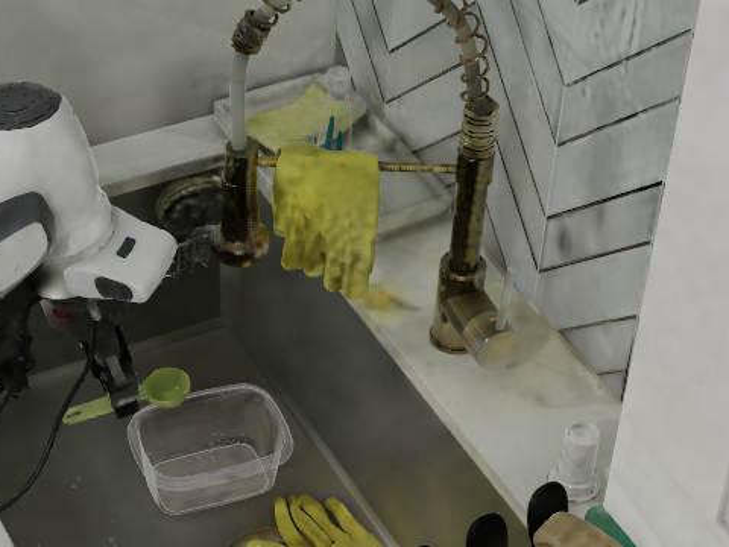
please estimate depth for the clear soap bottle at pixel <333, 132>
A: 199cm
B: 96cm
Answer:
A
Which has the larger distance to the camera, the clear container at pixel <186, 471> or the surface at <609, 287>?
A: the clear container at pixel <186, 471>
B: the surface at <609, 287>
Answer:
A
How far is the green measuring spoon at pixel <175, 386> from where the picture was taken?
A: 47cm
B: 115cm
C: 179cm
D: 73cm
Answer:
C
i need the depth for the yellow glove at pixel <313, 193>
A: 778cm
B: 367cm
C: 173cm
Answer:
C
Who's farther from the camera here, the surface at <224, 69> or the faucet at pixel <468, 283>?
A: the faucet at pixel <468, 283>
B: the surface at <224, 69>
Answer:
B
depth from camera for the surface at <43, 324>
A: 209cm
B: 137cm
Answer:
A
